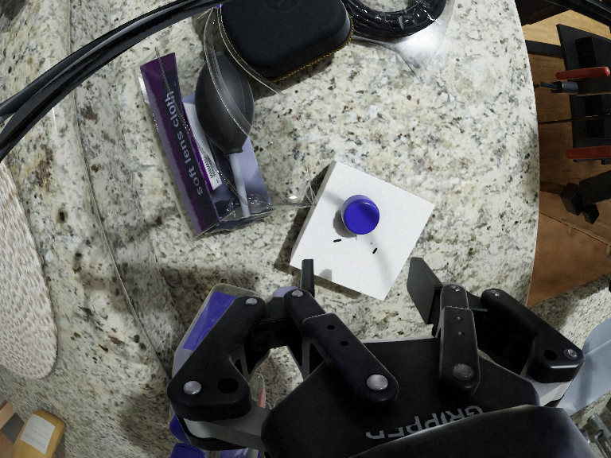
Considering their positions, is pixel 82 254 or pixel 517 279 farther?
pixel 517 279

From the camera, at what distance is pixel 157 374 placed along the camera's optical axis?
0.249m

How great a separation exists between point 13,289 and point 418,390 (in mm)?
370

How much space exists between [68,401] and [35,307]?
0.552 feet

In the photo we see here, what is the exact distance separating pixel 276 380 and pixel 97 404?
0.803 ft

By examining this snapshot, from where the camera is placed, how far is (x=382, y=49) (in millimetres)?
248

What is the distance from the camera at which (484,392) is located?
0.213 ft

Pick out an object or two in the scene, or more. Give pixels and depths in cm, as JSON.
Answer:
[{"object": "purple packaging", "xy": [173, 77], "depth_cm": 19.4}]

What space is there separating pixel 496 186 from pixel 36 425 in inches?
28.15

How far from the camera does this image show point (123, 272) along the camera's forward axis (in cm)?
25.1

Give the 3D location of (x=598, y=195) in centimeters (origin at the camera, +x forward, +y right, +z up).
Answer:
(27.3, 41.7, 4.8)

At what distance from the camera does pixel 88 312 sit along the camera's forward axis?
8.30 inches

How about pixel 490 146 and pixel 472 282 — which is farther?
pixel 472 282

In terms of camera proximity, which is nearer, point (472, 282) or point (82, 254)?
point (82, 254)

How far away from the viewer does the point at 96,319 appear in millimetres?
212

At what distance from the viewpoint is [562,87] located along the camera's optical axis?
0.260m

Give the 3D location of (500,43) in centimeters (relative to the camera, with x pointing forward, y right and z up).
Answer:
(23.6, 21.7, 20.7)

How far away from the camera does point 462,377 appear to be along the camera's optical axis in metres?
0.065
